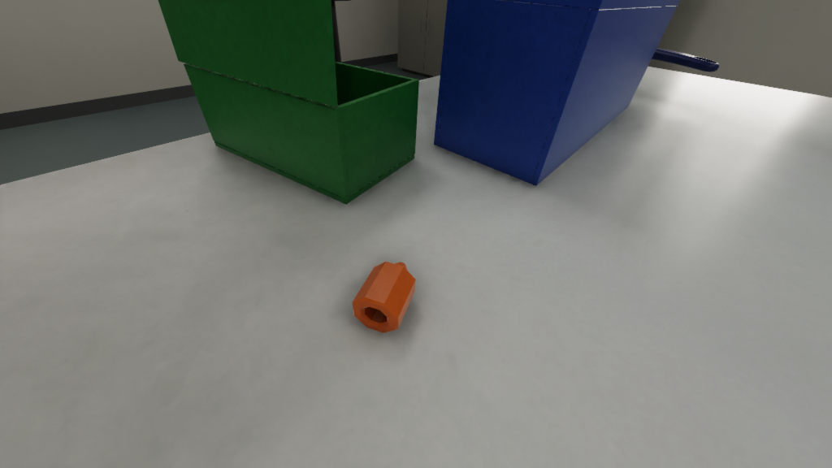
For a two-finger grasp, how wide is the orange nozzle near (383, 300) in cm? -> 2.4 centimeters
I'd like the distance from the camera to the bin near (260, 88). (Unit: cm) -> 20.9 centimeters
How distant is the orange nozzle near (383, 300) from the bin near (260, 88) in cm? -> 17.6 centimeters
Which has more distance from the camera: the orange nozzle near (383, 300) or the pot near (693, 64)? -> The pot
